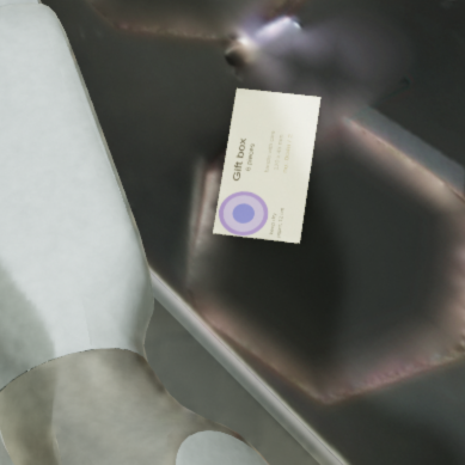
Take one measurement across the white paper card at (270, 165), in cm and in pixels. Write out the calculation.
Real span ≈ 4.8 cm
Opposite edges: (224, 159), (309, 171)
Span in the image = √((309 − 224)² + (171 − 159)²) = 86 px
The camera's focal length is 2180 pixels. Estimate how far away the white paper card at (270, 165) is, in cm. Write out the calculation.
Distance = focal length × real span ÷ span in the image = 2180 × 4.8 ÷ 86 = 121.7 cm
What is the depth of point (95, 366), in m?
0.875
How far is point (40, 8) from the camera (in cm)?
97.5
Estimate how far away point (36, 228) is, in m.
0.907
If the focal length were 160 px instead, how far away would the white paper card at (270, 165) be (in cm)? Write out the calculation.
Distance = focal length × real span ÷ span in the image = 160 × 4.8 ÷ 86 = 8.9 cm
